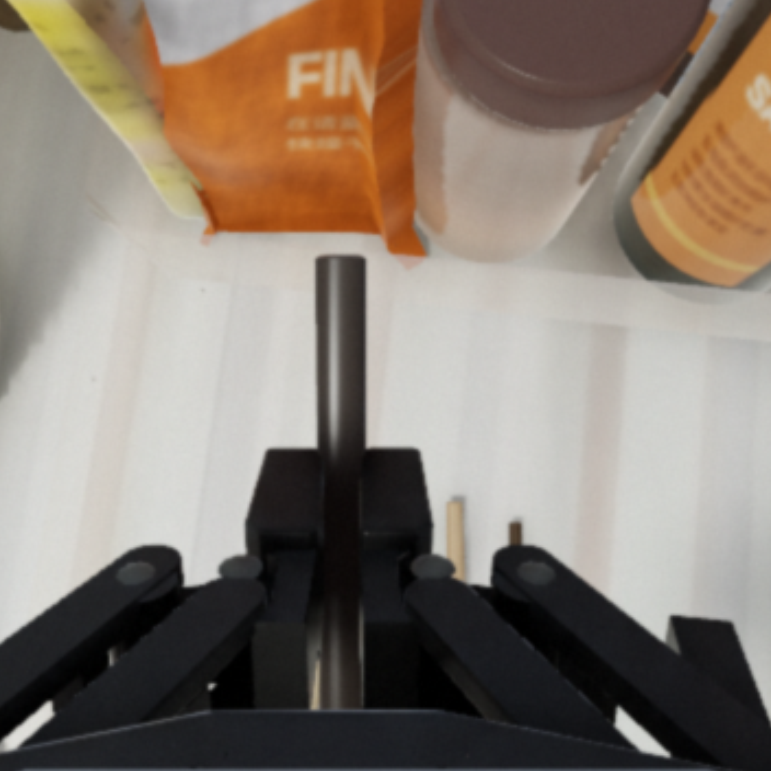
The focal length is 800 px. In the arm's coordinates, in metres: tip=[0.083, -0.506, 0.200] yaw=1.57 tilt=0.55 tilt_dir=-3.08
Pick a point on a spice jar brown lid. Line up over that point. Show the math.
Spice jar brown lid: pixel (548, 58)
Where the gripper would land: (373, 504)
Offset right in the image ≈ 0.038 m
Offset up in the image ≈ 0.089 m
Image right, in the arm's axes = (cos(yaw), sin(yaw)) = (cos(1.57), sin(1.57)) = (0.001, 1.000)
Image up, in the arm's axes = (-sin(yaw), cos(yaw)) = (-1.000, 0.001)
Move = offset right × image right + offset up × image up = 0.038 × (0.001, 1.000) + 0.089 × (-1.000, 0.001) = (-0.089, 0.038) m
Goal = tip + move = (0.083, -0.506) + (-0.089, 0.038) = (-0.006, -0.468) m
Distance to move = √((-0.089)² + 0.038²) = 0.097 m
Lined up before the move (within 0.02 m)? 0.097 ≥ 0.02, so no
